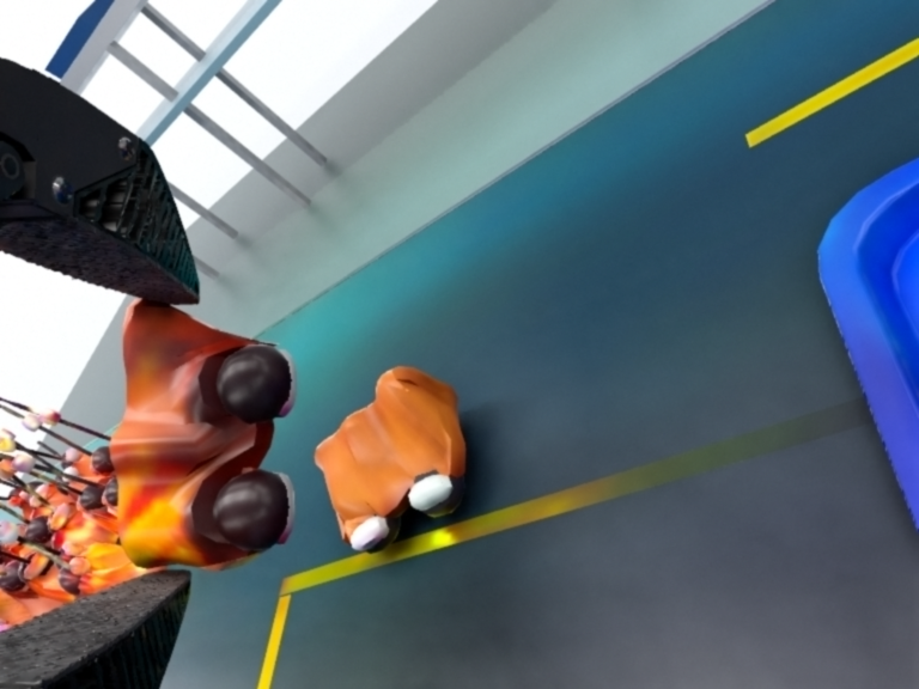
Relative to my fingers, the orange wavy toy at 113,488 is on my left.
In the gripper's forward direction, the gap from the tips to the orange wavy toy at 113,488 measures 18.7 centimetres.
